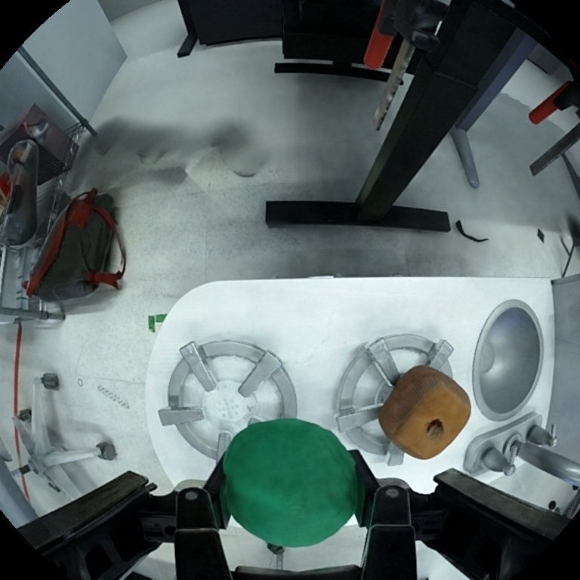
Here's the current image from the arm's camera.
[request] I want to know how far the gray sink bowl @ (499, 362) is from the camera. In cm, please.
[reply] From the lens, the gray sink bowl @ (499, 362) is about 28.5cm away.
[request] Has the tap knob @ (497, 461) got more than 40cm of space between it and the camera? Write 1 for yes and 0 for no.
[reply] 0
[request] Please compare pixel (519, 324) and the backpack @ (62, 260) and say which is nearer to the camera.
[reply] Of pixel (519, 324) and the backpack @ (62, 260), the one in front from the camera's view is pixel (519, 324).
[request] Depth comparison between the green ball @ (307, 468) and the office chair @ (50, 383): which is farther?
[reply] In terms of distance to the camera, between the green ball @ (307, 468) and the office chair @ (50, 383) the larger belongs to the office chair.
[request] Of the two, the tap spout @ (523, 447) and pixel (495, 284), which is closest to the camera?
[reply] Between the tap spout @ (523, 447) and pixel (495, 284), the lens is nearest to the tap spout @ (523, 447).
[request] How much distance separates the camera from pixel (411, 482) in cm?
[reply] The distance between the lens and pixel (411, 482) is 21.1cm.
[request] i need the depth for pixel (277, 28)
In cm, please.
[reply] The estimated depth of pixel (277, 28) from the camera is 79.4cm.
[request] Please report the distance between the lens and pixel (204, 357). In cm, please.
[reply] The z-distance from the camera to pixel (204, 357) is 21.5cm.
